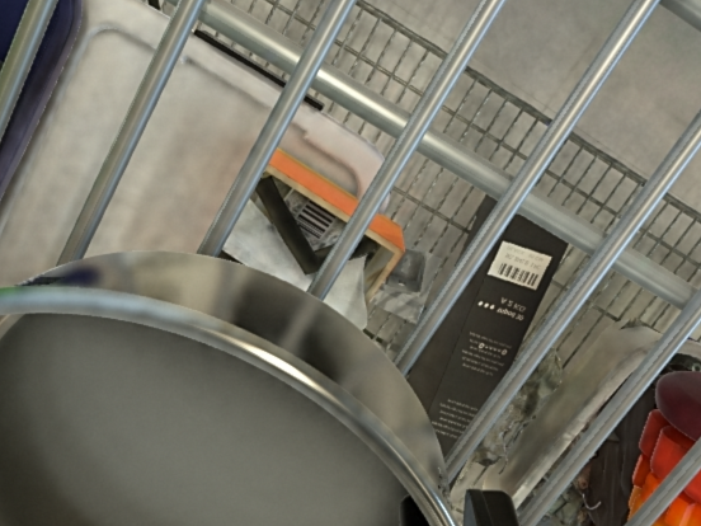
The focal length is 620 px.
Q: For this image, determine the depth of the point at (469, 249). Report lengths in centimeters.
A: 10.7 centimeters
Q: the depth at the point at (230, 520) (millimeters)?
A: 111 millimeters
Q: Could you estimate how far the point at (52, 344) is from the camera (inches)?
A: 4.1 inches
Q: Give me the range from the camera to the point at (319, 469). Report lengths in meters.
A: 0.105 meters
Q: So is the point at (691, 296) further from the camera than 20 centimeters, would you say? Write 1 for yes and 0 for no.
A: 0
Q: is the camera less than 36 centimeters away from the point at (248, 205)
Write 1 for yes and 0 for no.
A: 0
